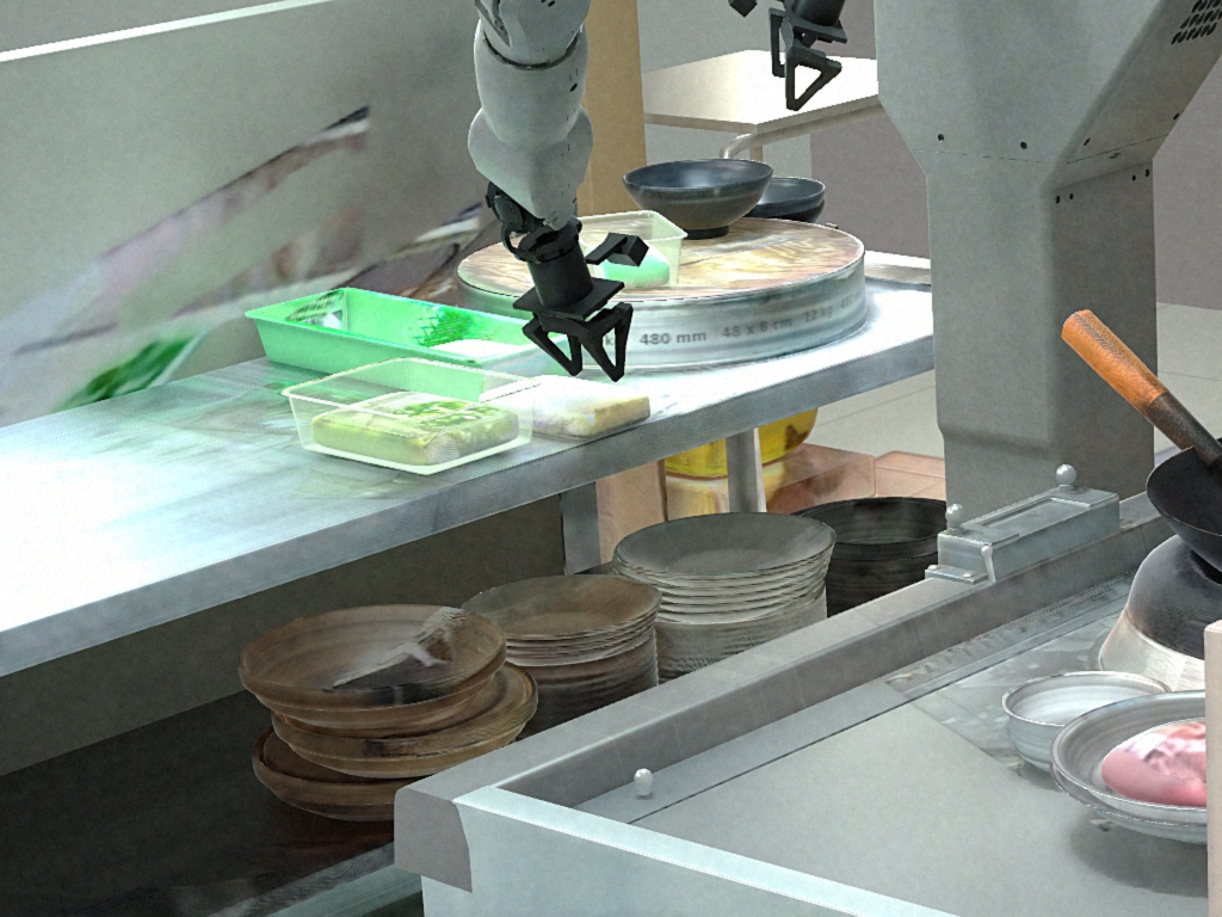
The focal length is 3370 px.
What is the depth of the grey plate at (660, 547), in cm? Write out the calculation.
Physical span ≈ 25.1 cm
Opposite edges: (615, 552), (836, 538)
Apparent span = sqrt((836 - 615)^2 + (552 - 538)^2) = 221 px
Depth = focal length * physical span / apparent span = 3370 * 25.1 / 221 = 382.7 cm
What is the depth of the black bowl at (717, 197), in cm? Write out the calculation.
Physical span ≈ 15.0 cm
Opposite edges: (632, 199), (760, 199)
Apparent span = 760 - 632 = 128 px
Depth = focal length * physical span / apparent span = 3370 * 15.0 / 128 = 394.9 cm
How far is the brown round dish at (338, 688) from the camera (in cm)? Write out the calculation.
Physical span ≈ 27.1 cm
Opposite edges: (239, 677), (505, 655)
Apparent span = sqrt((505 - 239)^2 + (677 - 655)^2) = 267 px
Depth = focal length * physical span / apparent span = 3370 * 27.1 / 267 = 342.0 cm
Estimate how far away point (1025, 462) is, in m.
3.421
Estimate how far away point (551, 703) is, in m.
3.612
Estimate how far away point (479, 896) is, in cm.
253.1
